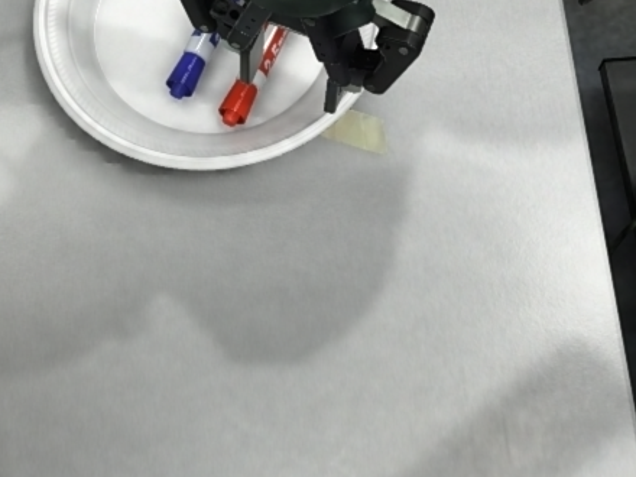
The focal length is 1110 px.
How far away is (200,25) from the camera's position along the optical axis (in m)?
0.597

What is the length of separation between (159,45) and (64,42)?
0.198 feet

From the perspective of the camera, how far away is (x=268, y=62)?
0.696 metres

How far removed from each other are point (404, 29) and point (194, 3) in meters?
0.114

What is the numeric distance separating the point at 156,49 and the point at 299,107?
0.103m

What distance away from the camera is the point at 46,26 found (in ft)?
2.274

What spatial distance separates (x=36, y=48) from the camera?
688 mm

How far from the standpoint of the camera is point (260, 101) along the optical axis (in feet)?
2.306

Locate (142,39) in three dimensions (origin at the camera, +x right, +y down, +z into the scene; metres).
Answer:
(-0.114, -0.129, 0.716)

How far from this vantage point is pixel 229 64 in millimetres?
711

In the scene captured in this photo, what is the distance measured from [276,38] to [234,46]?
10.1cm

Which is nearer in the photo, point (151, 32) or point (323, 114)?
point (323, 114)

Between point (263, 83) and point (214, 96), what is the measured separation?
0.033 m

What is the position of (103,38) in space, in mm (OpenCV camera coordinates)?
(-139, -130, 716)

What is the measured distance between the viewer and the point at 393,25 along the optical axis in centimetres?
54.7

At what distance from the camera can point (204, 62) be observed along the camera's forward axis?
2.293ft

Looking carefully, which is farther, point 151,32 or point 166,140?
point 151,32

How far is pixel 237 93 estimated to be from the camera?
685 millimetres

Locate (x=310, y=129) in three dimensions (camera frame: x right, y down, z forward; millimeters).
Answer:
(-5, -66, 667)

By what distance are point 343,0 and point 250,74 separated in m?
0.134
